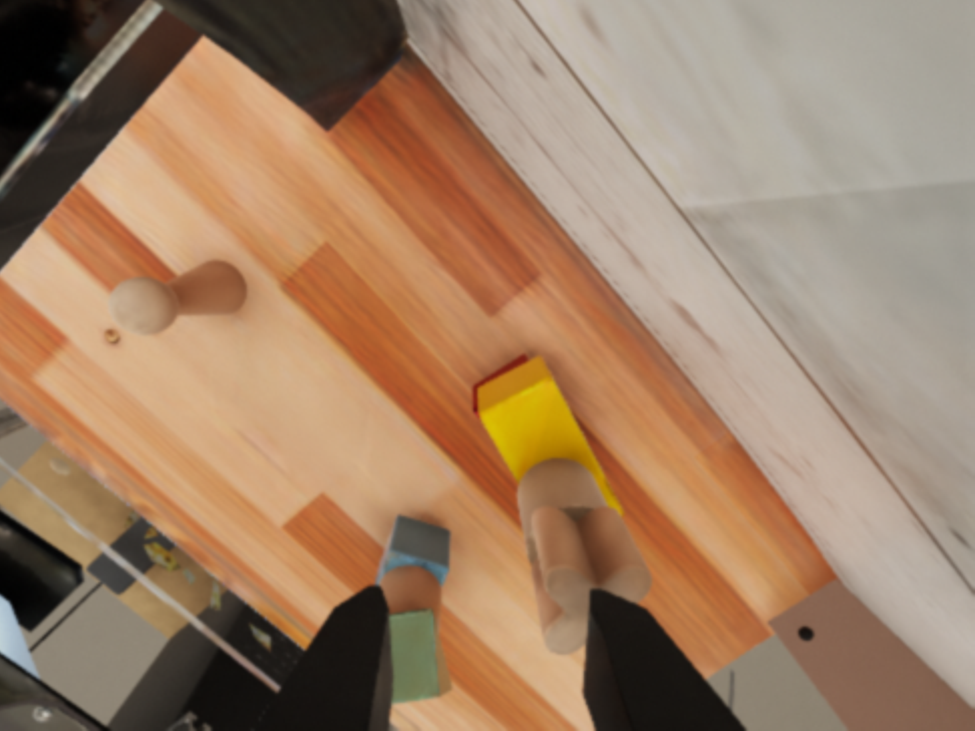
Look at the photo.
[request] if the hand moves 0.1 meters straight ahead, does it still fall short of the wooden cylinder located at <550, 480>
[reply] No.
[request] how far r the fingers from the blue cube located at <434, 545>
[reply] About 0.13 meters.
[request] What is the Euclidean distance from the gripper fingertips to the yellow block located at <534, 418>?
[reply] About 0.07 meters.
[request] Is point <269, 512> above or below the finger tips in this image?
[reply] Above.
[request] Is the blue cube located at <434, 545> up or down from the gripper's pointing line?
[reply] Down.
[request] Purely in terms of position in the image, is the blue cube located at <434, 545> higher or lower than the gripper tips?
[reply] Higher.
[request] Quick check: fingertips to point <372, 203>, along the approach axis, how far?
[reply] About 0.13 meters.
